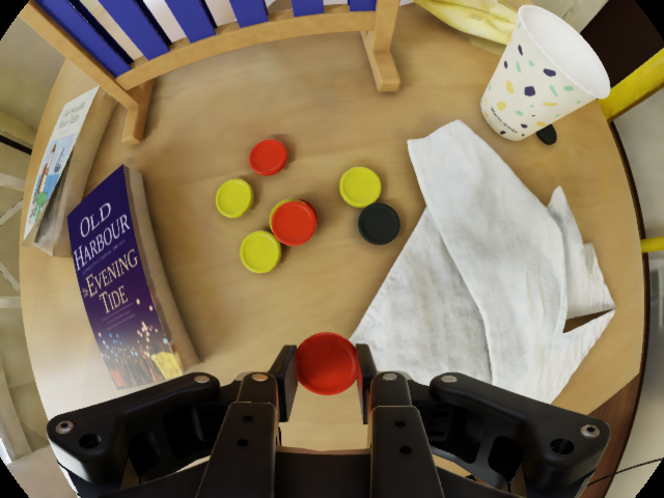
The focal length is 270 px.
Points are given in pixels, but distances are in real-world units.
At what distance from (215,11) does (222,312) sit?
0.37 metres

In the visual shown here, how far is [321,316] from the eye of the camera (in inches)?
7.74

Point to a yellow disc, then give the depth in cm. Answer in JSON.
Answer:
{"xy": [236, 205], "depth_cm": 20.1}

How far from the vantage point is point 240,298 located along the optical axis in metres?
0.20

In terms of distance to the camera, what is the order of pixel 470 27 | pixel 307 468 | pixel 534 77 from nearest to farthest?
1. pixel 307 468
2. pixel 534 77
3. pixel 470 27

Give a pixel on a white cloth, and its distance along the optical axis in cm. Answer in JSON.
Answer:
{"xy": [480, 259], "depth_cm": 17.5}

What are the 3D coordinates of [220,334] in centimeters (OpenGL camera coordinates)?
(-9.0, -6.9, -19.7)

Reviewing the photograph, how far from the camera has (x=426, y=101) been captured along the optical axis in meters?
0.21

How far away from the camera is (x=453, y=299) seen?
185 mm

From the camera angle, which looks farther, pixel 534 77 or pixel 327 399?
pixel 327 399

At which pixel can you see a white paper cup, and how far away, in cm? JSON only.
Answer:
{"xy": [517, 103], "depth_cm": 15.6}

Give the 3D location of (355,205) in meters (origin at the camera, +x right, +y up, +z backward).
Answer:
(0.017, 0.032, -0.200)

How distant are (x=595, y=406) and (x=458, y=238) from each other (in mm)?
306

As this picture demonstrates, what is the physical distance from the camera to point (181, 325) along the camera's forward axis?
7.60 inches

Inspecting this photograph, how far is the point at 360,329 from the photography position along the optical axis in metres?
0.18

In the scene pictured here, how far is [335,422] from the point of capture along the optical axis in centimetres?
18.8

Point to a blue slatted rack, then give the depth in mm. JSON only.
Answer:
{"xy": [135, 22], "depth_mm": 113}

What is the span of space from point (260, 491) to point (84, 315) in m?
0.31

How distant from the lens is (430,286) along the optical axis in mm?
184

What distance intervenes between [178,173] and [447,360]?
0.888 feet

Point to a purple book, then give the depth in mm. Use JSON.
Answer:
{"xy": [130, 261], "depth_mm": 174}

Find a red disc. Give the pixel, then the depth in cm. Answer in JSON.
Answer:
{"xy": [319, 362], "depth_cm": 11.9}

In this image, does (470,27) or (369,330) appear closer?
(369,330)
